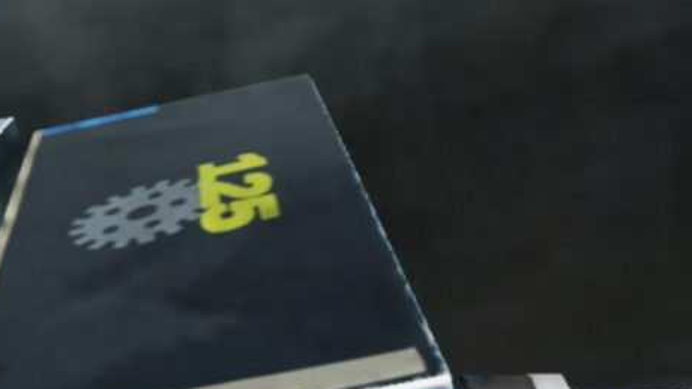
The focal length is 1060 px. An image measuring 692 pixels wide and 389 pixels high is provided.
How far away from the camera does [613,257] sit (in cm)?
38.4

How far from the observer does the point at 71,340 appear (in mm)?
163

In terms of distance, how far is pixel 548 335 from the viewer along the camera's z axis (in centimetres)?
39.7

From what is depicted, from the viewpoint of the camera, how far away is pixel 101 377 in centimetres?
15.0

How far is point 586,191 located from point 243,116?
0.535 feet

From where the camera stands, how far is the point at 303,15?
1.156ft

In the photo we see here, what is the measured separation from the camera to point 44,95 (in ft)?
1.203

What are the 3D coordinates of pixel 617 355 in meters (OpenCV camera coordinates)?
(0.098, 0.059, 0.399)

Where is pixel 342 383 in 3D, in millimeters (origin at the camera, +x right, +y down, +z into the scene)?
(-1, 25, 140)

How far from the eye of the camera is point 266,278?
172mm

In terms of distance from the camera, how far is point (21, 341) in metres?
0.165

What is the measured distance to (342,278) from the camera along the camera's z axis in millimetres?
168

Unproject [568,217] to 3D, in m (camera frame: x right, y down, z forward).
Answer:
(0.076, 0.008, 0.378)
